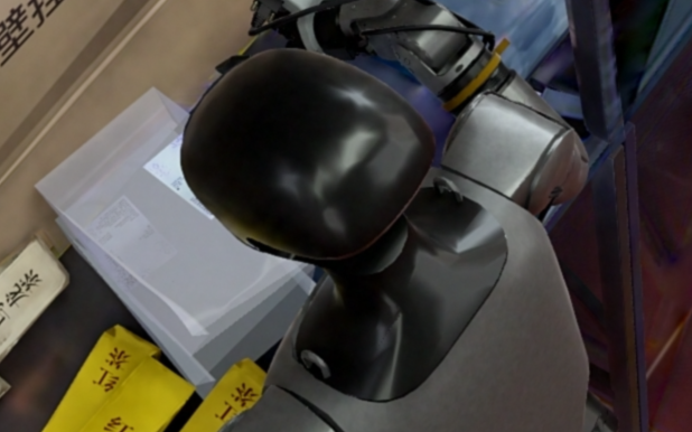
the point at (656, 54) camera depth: 1.3 metres
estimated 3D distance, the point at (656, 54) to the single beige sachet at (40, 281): 0.6 metres
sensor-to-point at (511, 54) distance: 1.3 metres
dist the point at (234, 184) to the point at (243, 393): 0.5 metres
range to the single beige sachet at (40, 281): 1.3 metres
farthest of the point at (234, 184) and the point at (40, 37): The point at (40, 37)
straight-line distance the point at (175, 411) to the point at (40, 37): 0.4 metres
